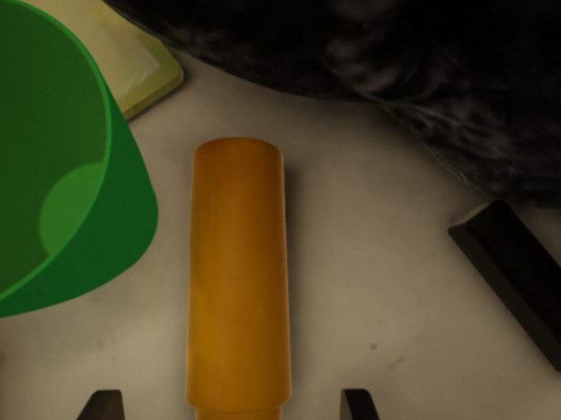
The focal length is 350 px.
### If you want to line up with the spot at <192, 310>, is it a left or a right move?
Left.

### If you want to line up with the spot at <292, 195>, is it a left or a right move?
Right.

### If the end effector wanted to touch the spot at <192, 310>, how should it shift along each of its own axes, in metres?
0.016 m left, 0.014 m up, 0.024 m forward.

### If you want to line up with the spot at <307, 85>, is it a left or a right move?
Right.

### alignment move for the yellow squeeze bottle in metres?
0.005 m right, 0.029 m up.

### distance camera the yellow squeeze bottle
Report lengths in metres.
~0.112 m.

